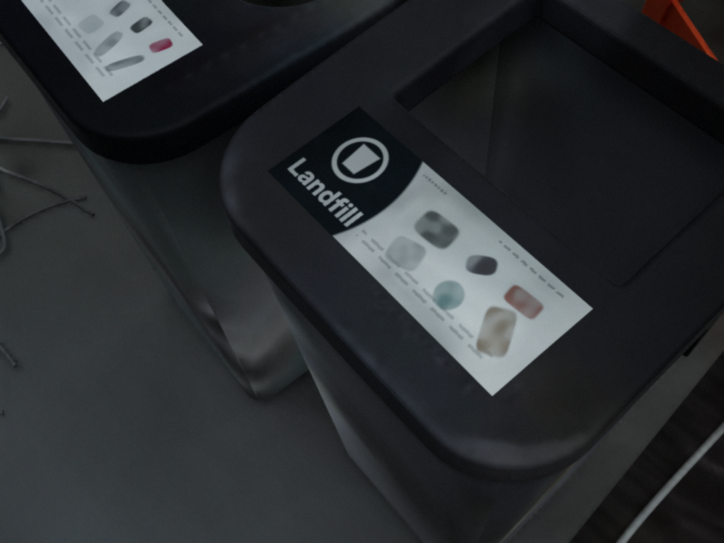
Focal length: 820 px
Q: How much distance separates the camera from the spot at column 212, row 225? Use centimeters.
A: 64.0
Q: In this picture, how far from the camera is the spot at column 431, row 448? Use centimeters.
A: 42.9
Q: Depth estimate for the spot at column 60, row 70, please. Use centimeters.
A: 55.4
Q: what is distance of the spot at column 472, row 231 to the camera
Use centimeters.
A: 46.5
